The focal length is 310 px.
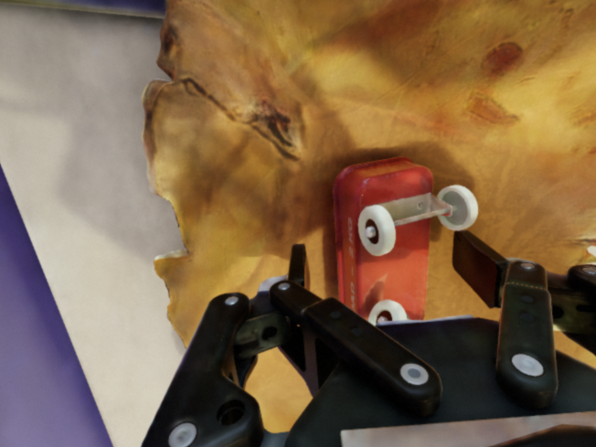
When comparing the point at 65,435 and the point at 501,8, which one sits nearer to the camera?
the point at 501,8

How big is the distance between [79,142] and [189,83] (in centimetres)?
9.6

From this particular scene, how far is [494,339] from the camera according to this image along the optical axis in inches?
3.19

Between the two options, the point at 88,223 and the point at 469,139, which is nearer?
the point at 469,139

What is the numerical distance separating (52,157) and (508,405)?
22.9 centimetres

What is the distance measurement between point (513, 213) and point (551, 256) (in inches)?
1.05

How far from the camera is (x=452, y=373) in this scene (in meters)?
0.07

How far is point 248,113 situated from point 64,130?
0.12m

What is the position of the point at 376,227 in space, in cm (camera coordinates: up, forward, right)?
(-0.1, 11.8, 3.2)

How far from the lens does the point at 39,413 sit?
20.5 centimetres

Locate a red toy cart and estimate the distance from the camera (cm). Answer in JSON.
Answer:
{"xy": [392, 269], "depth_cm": 15.0}

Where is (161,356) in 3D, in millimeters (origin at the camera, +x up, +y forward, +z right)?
(-92, 225, -93)

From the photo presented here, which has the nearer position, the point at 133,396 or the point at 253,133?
the point at 253,133

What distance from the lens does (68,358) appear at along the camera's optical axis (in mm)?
229

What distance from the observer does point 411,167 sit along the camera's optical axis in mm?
138

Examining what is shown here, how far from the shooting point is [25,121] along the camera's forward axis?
0.17 m

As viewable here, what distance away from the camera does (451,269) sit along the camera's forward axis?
177 mm

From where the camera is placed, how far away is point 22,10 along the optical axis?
15.7 centimetres
